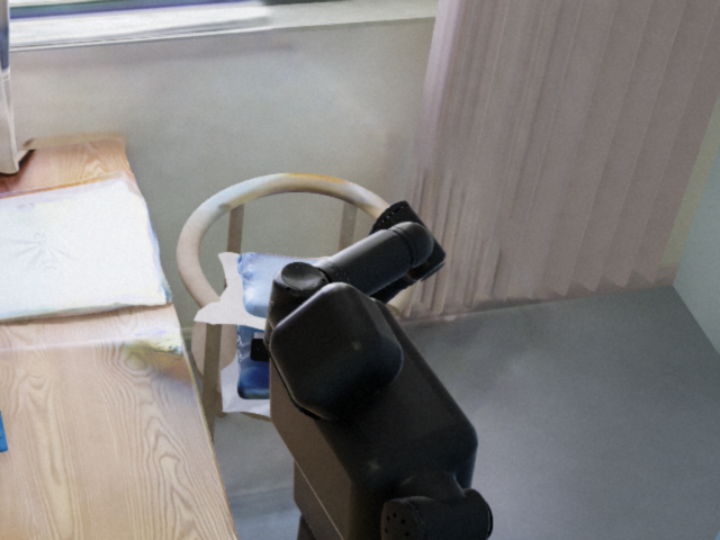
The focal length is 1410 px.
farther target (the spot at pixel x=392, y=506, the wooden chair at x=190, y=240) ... the wooden chair at x=190, y=240
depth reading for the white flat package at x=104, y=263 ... 2.77 metres
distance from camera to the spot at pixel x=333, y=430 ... 1.96 metres
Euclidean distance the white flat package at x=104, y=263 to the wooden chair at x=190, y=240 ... 0.23 metres
